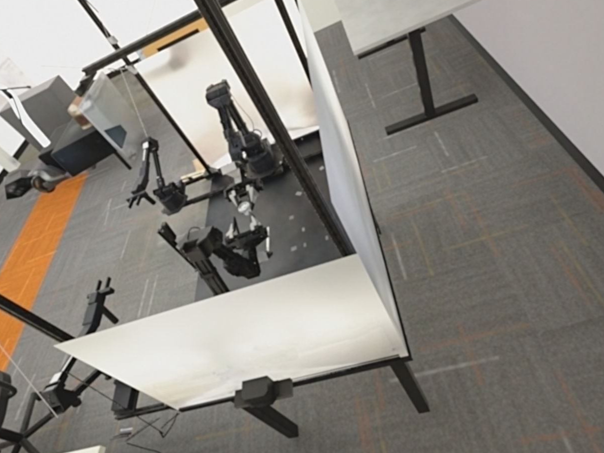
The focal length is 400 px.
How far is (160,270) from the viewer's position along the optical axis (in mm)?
2962

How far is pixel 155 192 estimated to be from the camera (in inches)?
76.29

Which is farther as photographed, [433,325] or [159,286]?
[159,286]

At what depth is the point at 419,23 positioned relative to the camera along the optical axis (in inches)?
90.42

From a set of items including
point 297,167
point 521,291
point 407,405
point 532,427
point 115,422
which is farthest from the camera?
point 115,422

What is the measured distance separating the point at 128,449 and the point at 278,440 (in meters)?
0.886

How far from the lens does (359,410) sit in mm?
1780

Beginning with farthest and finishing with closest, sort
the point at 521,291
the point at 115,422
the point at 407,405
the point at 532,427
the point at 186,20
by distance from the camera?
the point at 115,422 > the point at 521,291 > the point at 407,405 > the point at 532,427 > the point at 186,20

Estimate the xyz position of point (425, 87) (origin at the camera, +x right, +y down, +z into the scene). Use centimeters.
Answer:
(83.0, -93.5, 266.6)

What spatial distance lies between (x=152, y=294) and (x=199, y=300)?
1461 millimetres

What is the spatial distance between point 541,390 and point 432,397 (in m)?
0.412

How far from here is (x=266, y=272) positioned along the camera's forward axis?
1501mm

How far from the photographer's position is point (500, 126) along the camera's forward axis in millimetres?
2541

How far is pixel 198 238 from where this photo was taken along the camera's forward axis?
1034 millimetres

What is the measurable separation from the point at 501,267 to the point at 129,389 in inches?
67.37

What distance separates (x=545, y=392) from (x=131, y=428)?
1.524m

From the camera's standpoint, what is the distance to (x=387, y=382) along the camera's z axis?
181.0 cm

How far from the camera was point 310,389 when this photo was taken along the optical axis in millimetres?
1930

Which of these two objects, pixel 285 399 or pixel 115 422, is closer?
pixel 285 399

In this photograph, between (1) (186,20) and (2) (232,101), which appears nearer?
(1) (186,20)

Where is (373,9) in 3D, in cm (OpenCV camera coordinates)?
(47.9, -145.1, 265.1)

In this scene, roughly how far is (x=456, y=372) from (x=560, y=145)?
145.8 cm

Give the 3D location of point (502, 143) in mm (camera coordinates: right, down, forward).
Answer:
(1233, -512, 2447)
